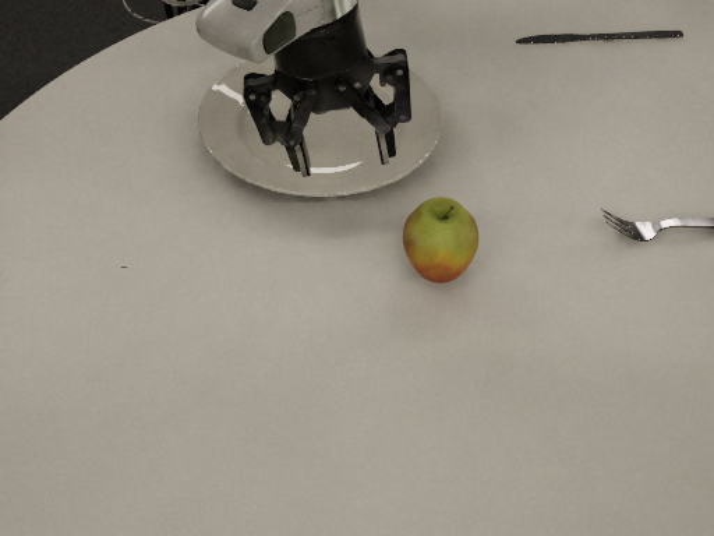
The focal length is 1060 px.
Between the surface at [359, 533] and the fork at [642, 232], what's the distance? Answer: Looks like 431 millimetres.
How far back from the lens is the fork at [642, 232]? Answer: It's about 1032 millimetres away.
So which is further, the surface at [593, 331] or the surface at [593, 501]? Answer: It's the surface at [593, 331].
